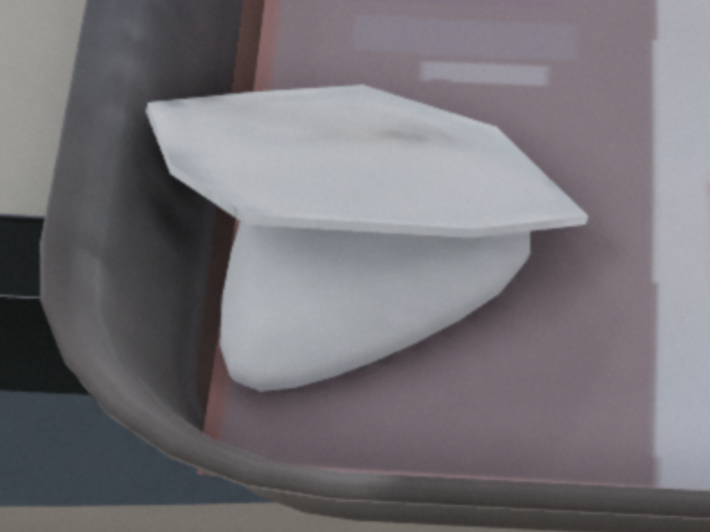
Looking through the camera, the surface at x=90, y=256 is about 66.5 cm away.
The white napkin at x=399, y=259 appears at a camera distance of 66.5 cm.
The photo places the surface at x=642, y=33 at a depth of 74.0 cm.
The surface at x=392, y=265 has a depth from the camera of 66.4 cm.
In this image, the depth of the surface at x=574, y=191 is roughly 70.4 cm.
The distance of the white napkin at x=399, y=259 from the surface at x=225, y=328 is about 3.8 cm.
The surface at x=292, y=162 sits 66.2 cm from the camera.
